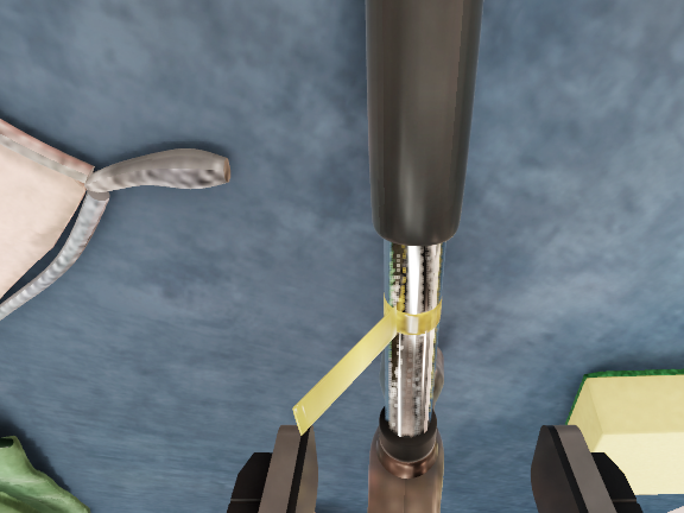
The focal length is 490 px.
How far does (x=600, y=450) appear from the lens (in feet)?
0.590

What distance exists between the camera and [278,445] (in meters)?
0.100

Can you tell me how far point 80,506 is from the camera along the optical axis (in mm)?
333

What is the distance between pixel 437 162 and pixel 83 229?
0.347 ft

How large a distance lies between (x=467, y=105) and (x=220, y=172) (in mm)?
70

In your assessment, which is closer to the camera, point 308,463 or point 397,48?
point 397,48

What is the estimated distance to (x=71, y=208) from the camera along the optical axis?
137 millimetres

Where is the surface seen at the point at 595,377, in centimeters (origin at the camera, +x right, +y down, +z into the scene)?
(10.2, 4.8, 18.7)

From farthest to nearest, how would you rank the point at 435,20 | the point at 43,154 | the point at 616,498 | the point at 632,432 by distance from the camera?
the point at 632,432 > the point at 43,154 > the point at 616,498 > the point at 435,20

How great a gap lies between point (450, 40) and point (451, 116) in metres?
0.011

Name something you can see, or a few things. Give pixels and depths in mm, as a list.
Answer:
- pink cloth [33, 197]: 134 mm

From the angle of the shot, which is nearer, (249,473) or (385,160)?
(385,160)

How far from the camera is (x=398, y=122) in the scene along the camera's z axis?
73 mm

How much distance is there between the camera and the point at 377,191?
8.4 centimetres

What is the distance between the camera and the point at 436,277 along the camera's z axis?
9.7cm

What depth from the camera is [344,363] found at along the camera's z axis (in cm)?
9.3

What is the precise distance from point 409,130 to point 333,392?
0.051 metres

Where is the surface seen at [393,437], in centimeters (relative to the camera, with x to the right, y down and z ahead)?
(1.4, 4.8, 12.9)
